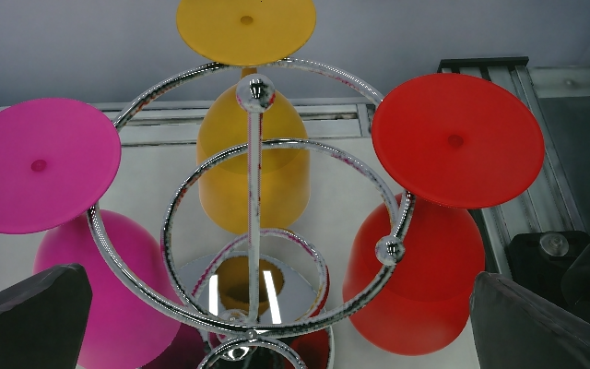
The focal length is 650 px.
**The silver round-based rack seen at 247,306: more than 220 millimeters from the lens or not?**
yes

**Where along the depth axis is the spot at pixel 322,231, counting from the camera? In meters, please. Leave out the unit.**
0.56

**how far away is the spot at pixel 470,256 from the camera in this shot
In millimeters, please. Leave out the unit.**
347

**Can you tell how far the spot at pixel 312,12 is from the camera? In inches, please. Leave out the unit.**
14

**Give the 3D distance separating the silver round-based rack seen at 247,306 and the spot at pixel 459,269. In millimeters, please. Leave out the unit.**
194

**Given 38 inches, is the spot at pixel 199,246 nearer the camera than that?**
yes

